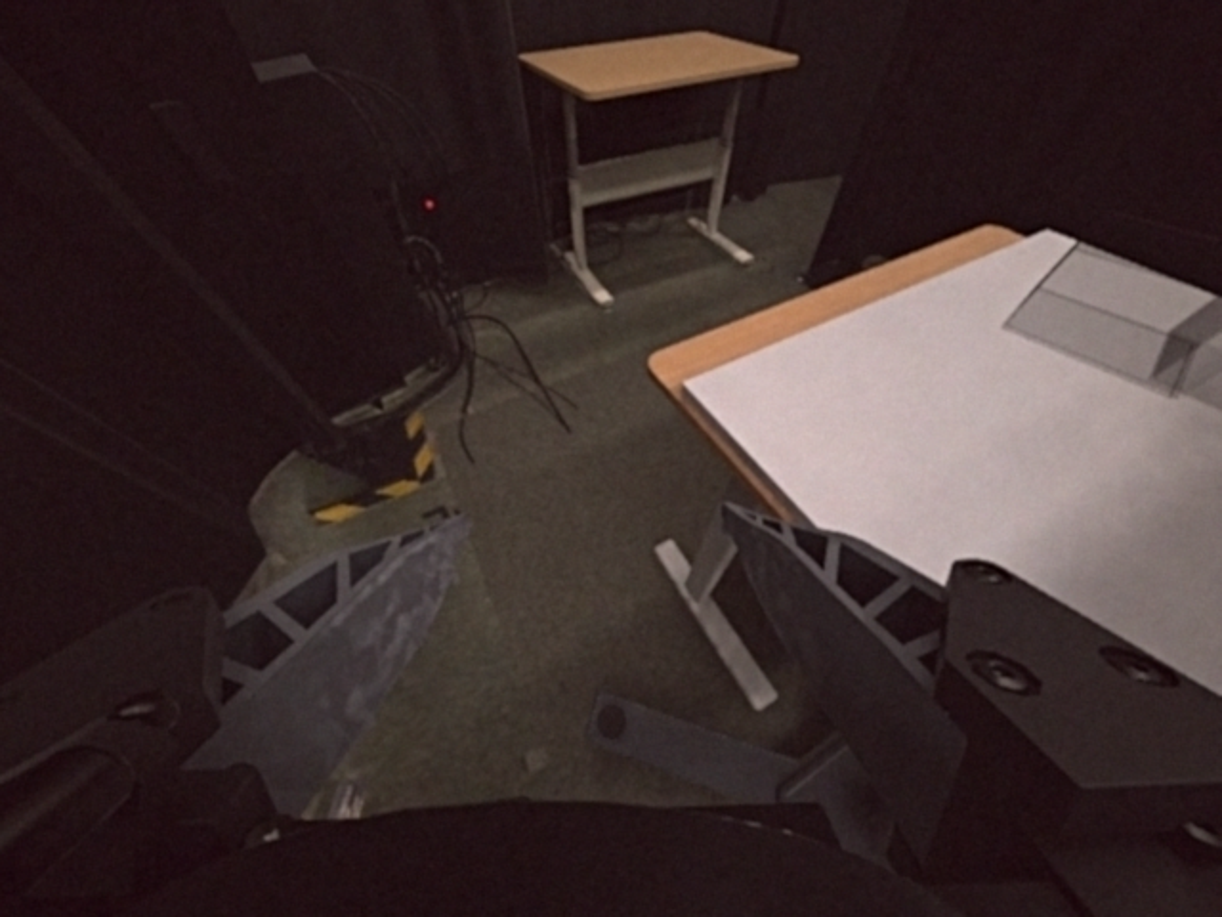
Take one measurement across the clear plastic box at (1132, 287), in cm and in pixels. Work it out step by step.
Physical size: about 20.6 cm
Edges: (1109, 374), (1151, 218)
Size in the image = sqrt((1151 - 1109)^2 + (374 - 218)^2) = 162 px
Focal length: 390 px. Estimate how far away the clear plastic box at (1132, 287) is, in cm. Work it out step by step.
Depth = focal length * physical size / size in the image = 390 * 20.6 / 162 = 49.6 cm
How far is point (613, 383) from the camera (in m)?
1.480
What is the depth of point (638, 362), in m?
1.546
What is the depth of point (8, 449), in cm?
60.1
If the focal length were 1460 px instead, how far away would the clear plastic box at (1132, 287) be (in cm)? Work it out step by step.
Depth = focal length * physical size / size in the image = 1460 * 20.6 / 162 = 185.7 cm
